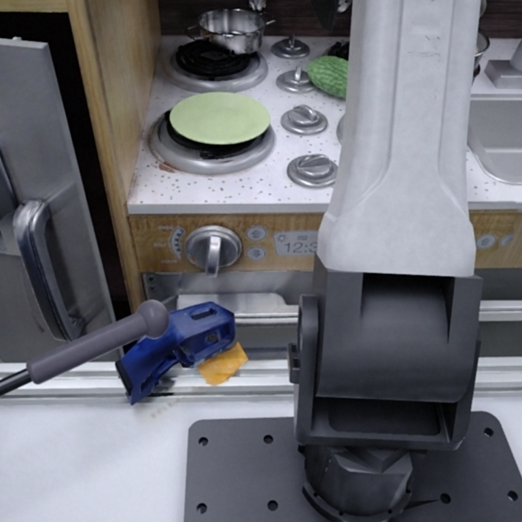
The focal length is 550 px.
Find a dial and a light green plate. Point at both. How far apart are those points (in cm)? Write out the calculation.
Dial: at (318, 167), depth: about 51.8 cm
Light green plate: at (251, 117), depth: about 55.9 cm
Difference in the image plane: about 8.7 cm
Depth difference = 55.9 - 51.8 = 4.1 cm
Straight-line distance = sqrt(difference in the image plane^2 + depth difference^2) = sqrt(8.7^2 + 4.1^2) = 9.6 cm
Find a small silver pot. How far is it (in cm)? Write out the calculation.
Position in the image: (243, 34)
Edge pixels: (188, 27), (262, 35)
Size in pixels = sqrt((262 - 188)^2 + (35 - 27)^2) = 74 px
Actual size: about 8.9 cm
Distance from the camera = focal length * actual size / size in pixels = 550 * 8.9 / 74 = 66.1 cm
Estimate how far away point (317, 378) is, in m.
0.250
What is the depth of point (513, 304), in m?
0.582
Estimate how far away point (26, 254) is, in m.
0.454
